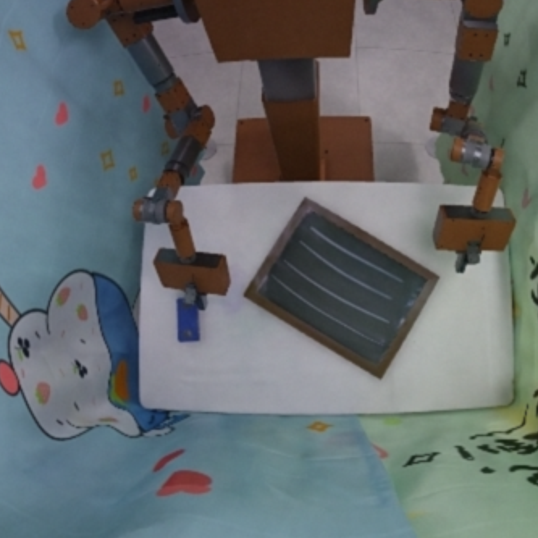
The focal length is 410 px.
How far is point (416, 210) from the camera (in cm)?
105.3
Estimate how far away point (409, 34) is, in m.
1.942
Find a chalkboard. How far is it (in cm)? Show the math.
Position in the image: (333, 296)
Edge pixels: (273, 245), (411, 329)
Span in the image = sqrt((411 - 273)^2 + (329 - 245)^2) = 162 px
Physical span ≈ 40.4 cm
Distance from the camera = focal length * physical span / span in the image = 410 * 40.4 / 162 = 102.2 cm
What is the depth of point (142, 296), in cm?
101.9
